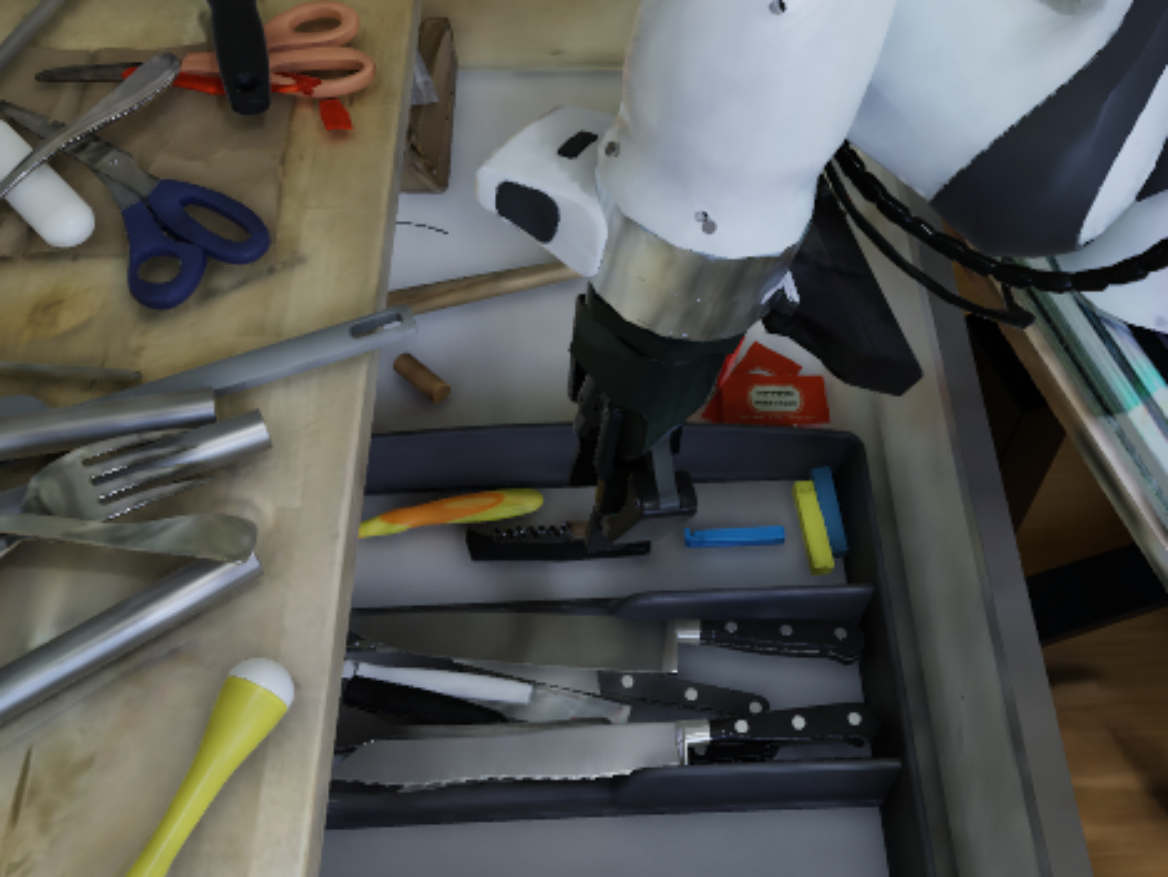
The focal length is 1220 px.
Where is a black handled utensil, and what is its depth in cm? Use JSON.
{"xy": [407, 706], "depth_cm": 70.3}
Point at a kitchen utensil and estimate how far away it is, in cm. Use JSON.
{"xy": [105, 417], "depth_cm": 57.0}
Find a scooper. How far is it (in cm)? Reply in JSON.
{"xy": [225, 741], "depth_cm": 48.8}
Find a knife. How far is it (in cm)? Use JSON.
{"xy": [486, 756], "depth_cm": 67.0}
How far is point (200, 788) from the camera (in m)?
0.480
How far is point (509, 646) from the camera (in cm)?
71.8
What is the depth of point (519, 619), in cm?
73.1
